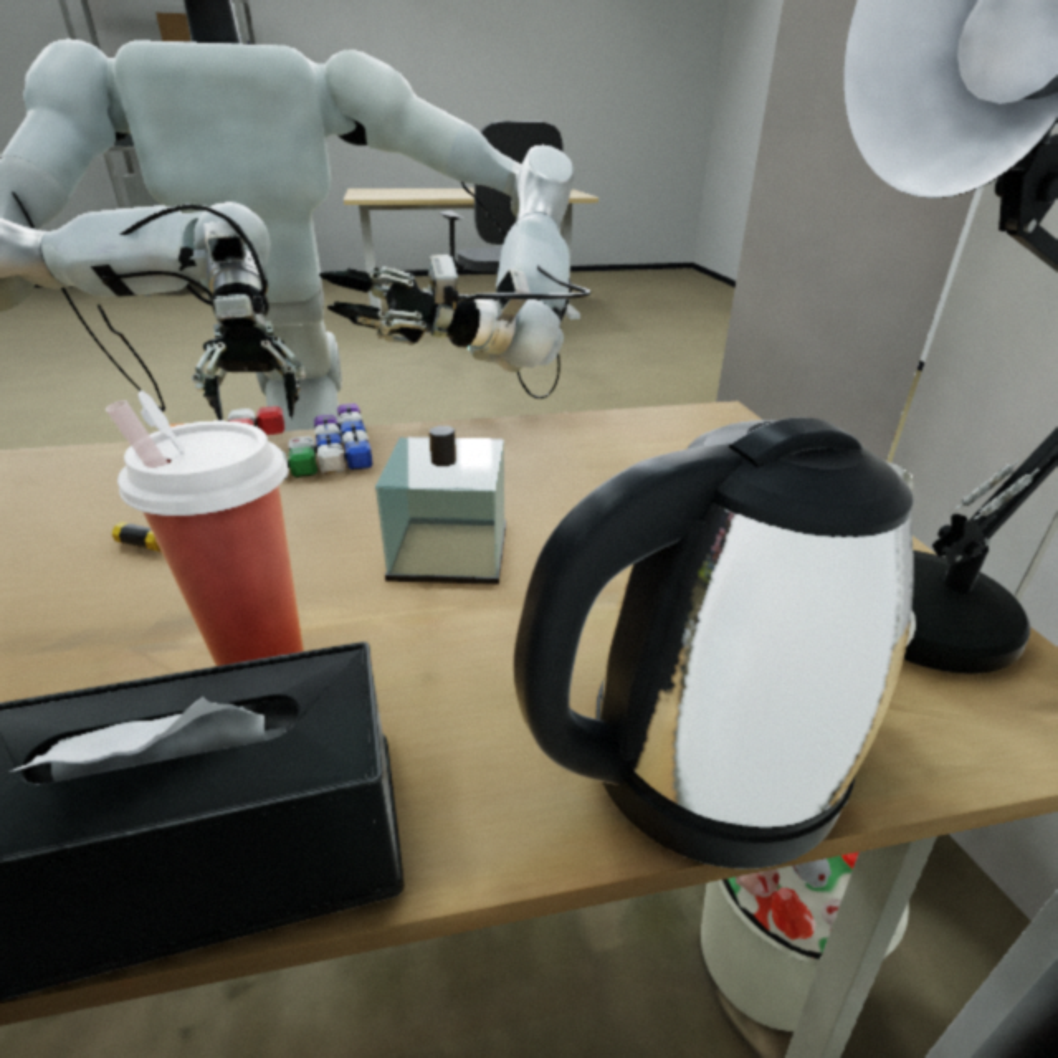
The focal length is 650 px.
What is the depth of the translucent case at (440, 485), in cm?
58.0
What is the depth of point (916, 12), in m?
0.334
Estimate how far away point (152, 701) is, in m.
0.344
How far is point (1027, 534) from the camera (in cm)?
96.0
